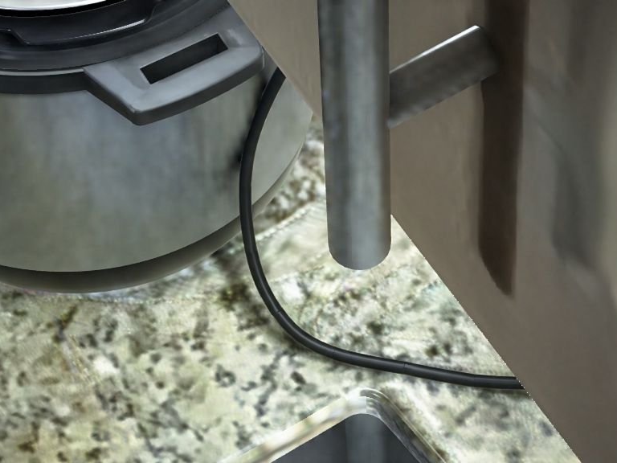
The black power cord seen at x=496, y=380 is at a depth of 115.5 cm.
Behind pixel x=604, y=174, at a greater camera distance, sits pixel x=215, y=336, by 78.6 cm.
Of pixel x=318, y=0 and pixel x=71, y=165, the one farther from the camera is pixel x=71, y=165.
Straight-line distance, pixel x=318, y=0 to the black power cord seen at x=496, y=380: 78.4 cm.
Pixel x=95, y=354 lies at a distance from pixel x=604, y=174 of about 79.9 cm.
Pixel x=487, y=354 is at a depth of 117.5 cm.
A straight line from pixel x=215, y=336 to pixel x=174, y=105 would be 18.4 cm long.
